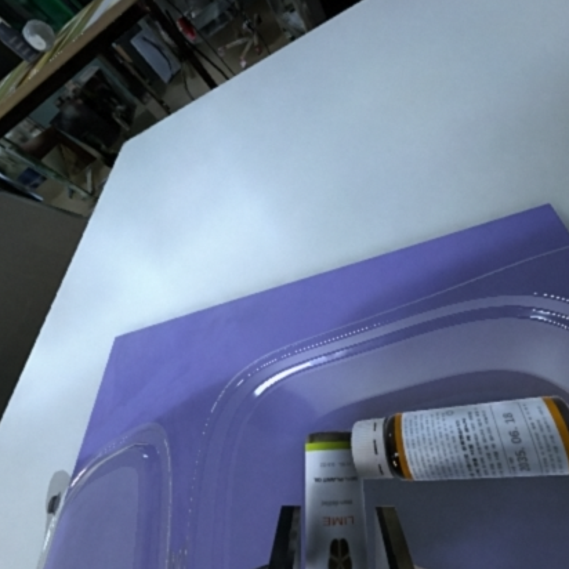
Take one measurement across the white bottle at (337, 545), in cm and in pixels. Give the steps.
Physical span: about 2.3 cm
Edge pixels: (305, 545), (367, 545)
Apparent span = 367 - 305 = 62 px
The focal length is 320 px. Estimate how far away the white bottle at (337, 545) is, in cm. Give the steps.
Distance = focal length * physical span / apparent span = 320 * 2.3 / 62 = 11.9 cm
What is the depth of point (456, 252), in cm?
17.4
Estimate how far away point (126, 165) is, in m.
0.464
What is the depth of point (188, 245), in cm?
29.4
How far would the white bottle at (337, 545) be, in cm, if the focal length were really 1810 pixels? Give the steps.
Distance = focal length * physical span / apparent span = 1810 * 2.3 / 62 = 67.1 cm
